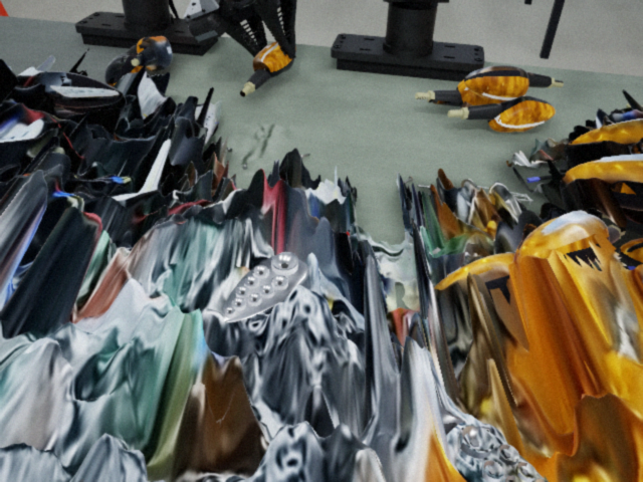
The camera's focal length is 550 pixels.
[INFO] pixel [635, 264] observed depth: 17 inches
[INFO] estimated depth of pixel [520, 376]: 13 inches
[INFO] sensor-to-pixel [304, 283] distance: 15 inches
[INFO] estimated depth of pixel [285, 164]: 19 inches
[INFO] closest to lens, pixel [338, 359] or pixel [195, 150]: pixel [338, 359]
